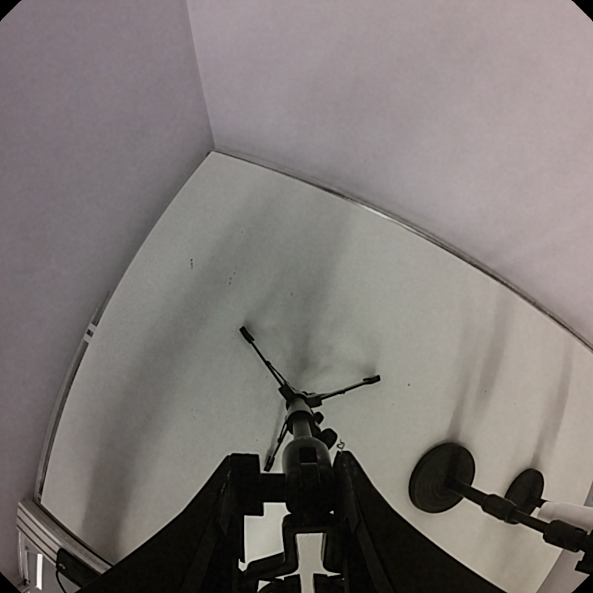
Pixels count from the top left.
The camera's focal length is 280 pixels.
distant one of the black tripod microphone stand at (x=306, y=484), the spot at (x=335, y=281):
the spot at (x=335, y=281)
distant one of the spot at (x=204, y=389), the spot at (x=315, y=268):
the spot at (x=315, y=268)
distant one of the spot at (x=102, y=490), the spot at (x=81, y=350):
the spot at (x=81, y=350)
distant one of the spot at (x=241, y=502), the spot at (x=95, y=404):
the spot at (x=95, y=404)
